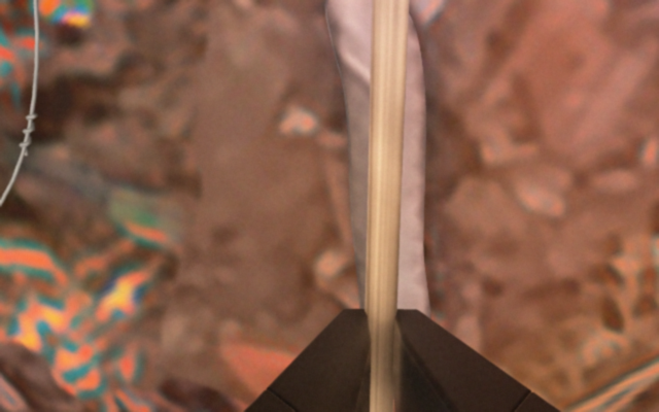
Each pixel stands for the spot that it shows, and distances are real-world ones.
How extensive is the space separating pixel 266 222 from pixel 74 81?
0.059 m

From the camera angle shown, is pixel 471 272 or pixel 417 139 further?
pixel 471 272

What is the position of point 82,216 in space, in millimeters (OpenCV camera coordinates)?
(-64, 3, 170)

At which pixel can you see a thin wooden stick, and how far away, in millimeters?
(383,13), 87 millimeters

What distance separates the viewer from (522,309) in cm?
18.1

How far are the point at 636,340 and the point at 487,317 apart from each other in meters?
0.042

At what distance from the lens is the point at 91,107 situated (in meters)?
0.160

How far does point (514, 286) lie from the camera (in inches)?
7.01

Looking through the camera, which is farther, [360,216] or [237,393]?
[237,393]

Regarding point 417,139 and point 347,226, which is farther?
point 347,226

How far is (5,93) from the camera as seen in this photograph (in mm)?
159

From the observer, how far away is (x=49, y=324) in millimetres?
181

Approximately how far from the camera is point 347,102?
14.8cm

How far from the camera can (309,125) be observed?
0.164m

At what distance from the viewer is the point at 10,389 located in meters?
0.189

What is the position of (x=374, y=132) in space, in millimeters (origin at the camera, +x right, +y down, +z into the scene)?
(6, -10, 93)

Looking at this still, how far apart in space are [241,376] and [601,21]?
0.440ft

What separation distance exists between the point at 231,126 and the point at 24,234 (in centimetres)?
6.2
